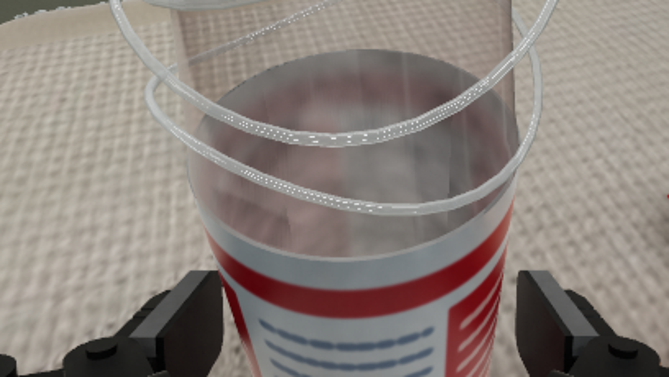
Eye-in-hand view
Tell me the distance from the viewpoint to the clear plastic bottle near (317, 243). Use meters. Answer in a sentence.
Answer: The clear plastic bottle near (317, 243) has a depth from the camera of 0.084 metres.
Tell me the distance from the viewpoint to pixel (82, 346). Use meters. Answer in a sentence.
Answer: Pixel (82, 346) has a depth from the camera of 0.108 metres.
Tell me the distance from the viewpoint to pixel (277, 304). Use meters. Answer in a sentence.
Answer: Pixel (277, 304) has a depth from the camera of 0.097 metres.
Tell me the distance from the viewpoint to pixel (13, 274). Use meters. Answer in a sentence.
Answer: Pixel (13, 274) has a depth from the camera of 0.258 metres.
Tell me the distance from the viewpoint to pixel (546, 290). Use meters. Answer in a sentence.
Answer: Pixel (546, 290) has a depth from the camera of 0.126 metres.
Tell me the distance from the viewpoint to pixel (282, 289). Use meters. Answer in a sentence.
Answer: Pixel (282, 289) has a depth from the camera of 0.093 metres.
